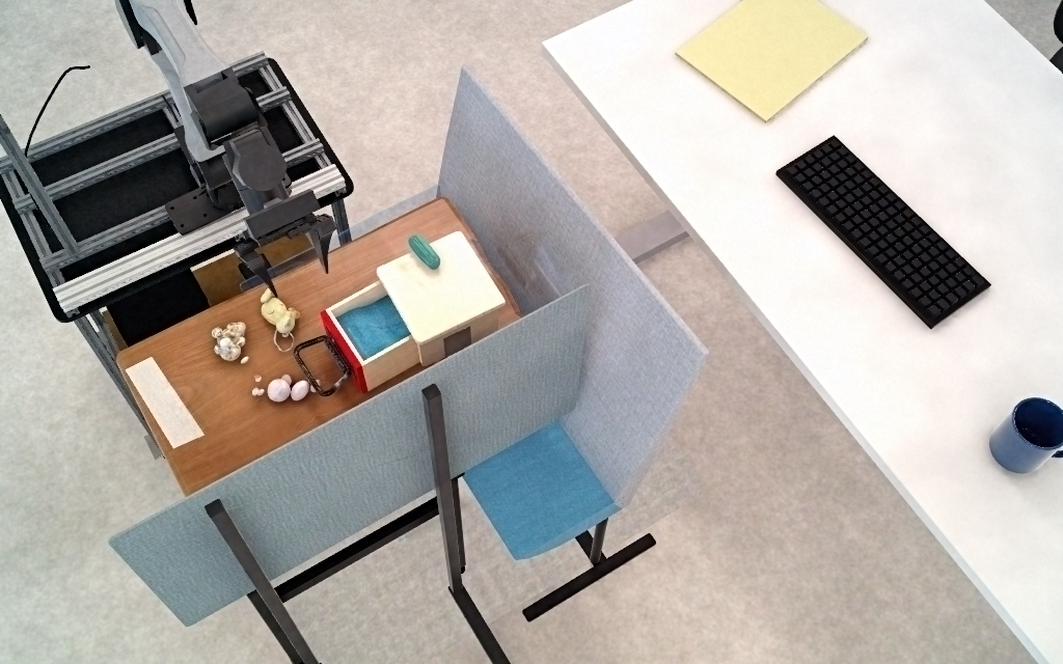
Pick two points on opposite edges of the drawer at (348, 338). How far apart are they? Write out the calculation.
Actual size ≈ 14.0 cm
Opposite edges: (330, 307), (376, 386)
Apparent size = √((376 − 330)² + (386 − 307)²) = 91 px
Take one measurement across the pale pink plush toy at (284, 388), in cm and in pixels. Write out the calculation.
Actual size ≈ 6.2 cm
Opposite edges: (267, 388), (309, 388)
Apparent size = 309 − 267 = 42 px
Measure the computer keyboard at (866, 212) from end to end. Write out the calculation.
Actual size ≈ 35.6 cm
Opposite edges: (806, 152), (961, 308)
Apparent size = √((961 − 806)² + (308 − 152)²) = 220 px
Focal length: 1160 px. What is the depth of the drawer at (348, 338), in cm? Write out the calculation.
Distance from the camera = focal length × actual size / apparent size = 1160 × 14.0 / 91 = 178.5 cm
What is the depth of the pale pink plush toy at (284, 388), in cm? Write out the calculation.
Distance from the camera = focal length × actual size / apparent size = 1160 × 6.2 / 42 = 171.2 cm
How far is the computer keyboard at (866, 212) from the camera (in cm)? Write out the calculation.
Distance from the camera = focal length × actual size / apparent size = 1160 × 35.6 / 220 = 187.7 cm
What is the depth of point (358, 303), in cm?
178.3
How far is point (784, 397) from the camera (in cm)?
252.6
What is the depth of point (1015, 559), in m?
1.612
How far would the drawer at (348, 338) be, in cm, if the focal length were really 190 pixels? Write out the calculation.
Distance from the camera = focal length × actual size / apparent size = 190 × 14.0 / 91 = 29.2 cm
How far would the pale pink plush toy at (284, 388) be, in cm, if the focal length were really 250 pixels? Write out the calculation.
Distance from the camera = focal length × actual size / apparent size = 250 × 6.2 / 42 = 36.9 cm
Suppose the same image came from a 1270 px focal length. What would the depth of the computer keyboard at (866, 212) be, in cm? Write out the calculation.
Distance from the camera = focal length × actual size / apparent size = 1270 × 35.6 / 220 = 205.5 cm
